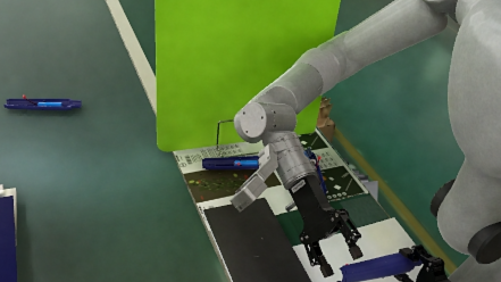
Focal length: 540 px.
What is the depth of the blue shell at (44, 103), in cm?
127.0
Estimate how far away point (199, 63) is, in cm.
113.2
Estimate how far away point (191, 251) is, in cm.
101.7
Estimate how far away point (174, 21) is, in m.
1.054
